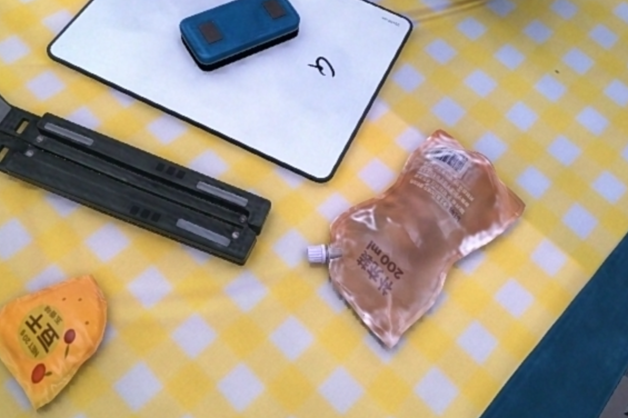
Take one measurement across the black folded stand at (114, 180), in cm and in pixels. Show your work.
True span ≈ 6.5 cm
Opposite edges: (101, 213), (129, 144)
Span in the image = √((129 - 101)² + (213 - 144)²) = 74 px
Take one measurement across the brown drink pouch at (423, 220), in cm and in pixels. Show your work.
True span ≈ 18.6 cm
Opposite edges: (346, 300), (486, 156)
Span in the image = √((486 - 346)² + (300 - 156)²) = 201 px
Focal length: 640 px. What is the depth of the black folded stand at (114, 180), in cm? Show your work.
Distance = focal length × true span / span in the image = 640 × 6.5 / 74 = 56.2 cm
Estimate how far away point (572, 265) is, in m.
0.584
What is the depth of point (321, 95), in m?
0.631
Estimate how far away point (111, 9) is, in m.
0.648
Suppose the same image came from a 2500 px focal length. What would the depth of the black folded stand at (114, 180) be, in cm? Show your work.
Distance = focal length × true span / span in the image = 2500 × 6.5 / 74 = 219.6 cm
